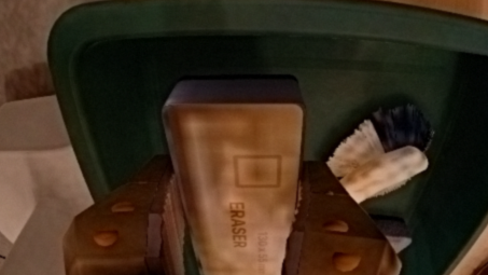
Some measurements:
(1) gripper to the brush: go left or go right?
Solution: Right!
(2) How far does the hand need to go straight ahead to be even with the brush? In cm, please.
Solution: Roughly 3.2 centimetres.
